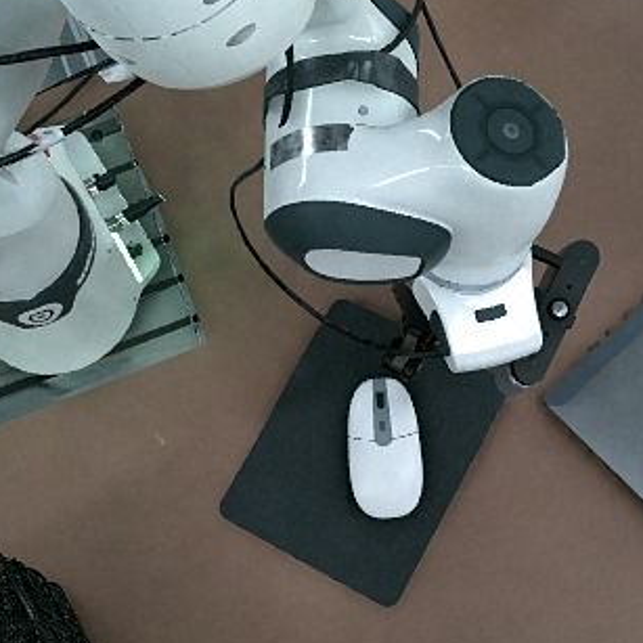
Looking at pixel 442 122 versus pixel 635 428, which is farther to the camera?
pixel 635 428

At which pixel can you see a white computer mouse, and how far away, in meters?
[390, 432], 1.027 meters

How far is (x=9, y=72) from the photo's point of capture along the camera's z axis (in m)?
0.77

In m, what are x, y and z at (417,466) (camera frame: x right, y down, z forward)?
(0.077, 0.115, 1.024)

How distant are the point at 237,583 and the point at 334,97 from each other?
0.44 metres

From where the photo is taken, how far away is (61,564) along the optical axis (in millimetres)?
1042

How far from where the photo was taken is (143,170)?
115.2 cm

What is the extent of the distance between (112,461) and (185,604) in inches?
5.29

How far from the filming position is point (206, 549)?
1038 mm

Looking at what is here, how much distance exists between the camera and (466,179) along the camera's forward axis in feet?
2.37

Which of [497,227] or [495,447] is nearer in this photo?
[497,227]

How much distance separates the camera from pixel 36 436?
107.9cm

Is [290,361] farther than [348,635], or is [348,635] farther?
[290,361]

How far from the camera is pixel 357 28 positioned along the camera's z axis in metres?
0.77

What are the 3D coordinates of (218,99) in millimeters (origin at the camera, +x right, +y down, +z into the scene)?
(-93, -201, 1170)

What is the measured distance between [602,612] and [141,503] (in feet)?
1.24

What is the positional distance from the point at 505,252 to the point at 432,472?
0.30 meters

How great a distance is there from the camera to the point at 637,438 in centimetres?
102.8
